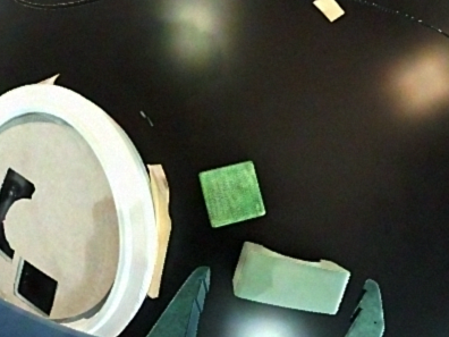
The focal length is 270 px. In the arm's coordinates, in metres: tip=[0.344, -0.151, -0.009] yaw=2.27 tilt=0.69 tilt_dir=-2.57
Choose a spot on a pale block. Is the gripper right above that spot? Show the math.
Pale block: at (265, 275)
Going straight down, the gripper lands at: (234, 245)
Error right in the image: about 0.014 m
Error up in the image: about -0.011 m
Image right, in the arm's axes = (cos(yaw), sin(yaw)) = (cos(2.27), sin(2.27)) = (-0.644, 0.765)
Image up, in the arm's axes = (-sin(yaw), cos(yaw)) = (-0.765, -0.644)
Move = error right * image right + error up * image up = 0.014 * (-0.644, 0.765) + (-0.011) * (-0.765, -0.644) = (-0.001, 0.018) m
Goal = tip + move = (0.344, -0.151) + (-0.001, 0.018) = (0.343, -0.133) m
Length of the move = sqrt((-0.001)^2 + 0.018^2) = 0.018 m
Lined up (within 0.02 m)? 0.018 < 0.02, so yes
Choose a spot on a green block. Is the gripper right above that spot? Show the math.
Green block: at (235, 184)
Going straight down, the gripper lands at: (234, 245)
Error right in the image: about -0.001 m
Error up in the image: about 0.038 m
Image right, in the arm's axes = (cos(yaw), sin(yaw)) = (cos(2.27), sin(2.27)) = (-0.644, 0.765)
Image up, in the arm's axes = (-sin(yaw), cos(yaw)) = (-0.765, -0.644)
Move = error right * image right + error up * image up = -0.001 * (-0.644, 0.765) + 0.038 * (-0.765, -0.644) = (-0.028, -0.025) m
Goal = tip + move = (0.344, -0.151) + (-0.028, -0.025) = (0.316, -0.176) m
Length of the move = sqrt((-0.028)^2 + (-0.025)^2) = 0.038 m
Lined up (within 0.02 m)? 0.038 >= 0.02, so no
